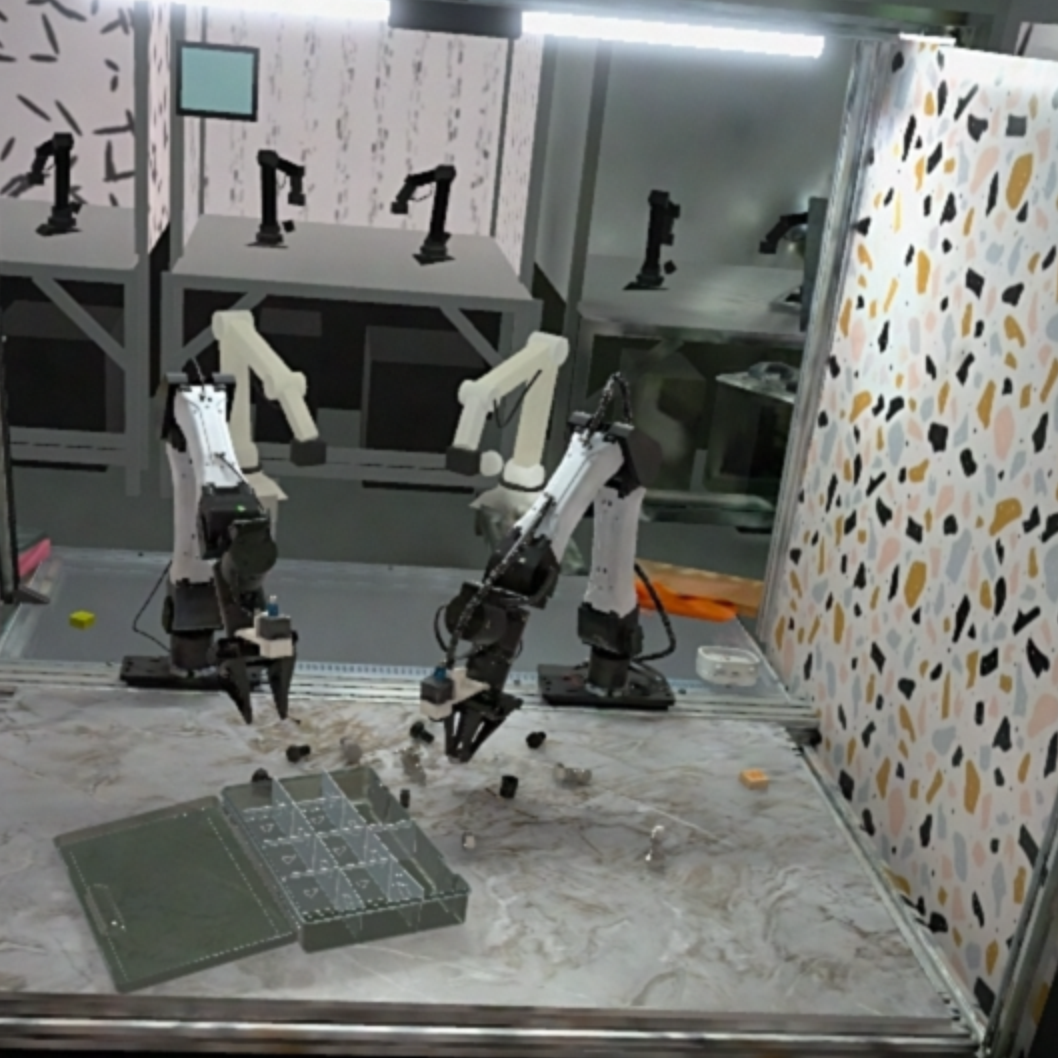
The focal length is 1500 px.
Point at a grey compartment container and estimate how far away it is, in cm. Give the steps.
Position in the image: (293, 859)
Endpoints: (80, 909), (428, 838)
Size in the image = sqrt((428 - 80)**2 + (909 - 838)**2) = 355 px
Actual size ~ 40.2 cm
Distance from the camera = focal length * actual size / size in the image = 1500 * 40.2 / 355 = 169.9 cm
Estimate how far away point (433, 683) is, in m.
1.827
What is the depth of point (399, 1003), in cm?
152.5
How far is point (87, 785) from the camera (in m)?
1.867
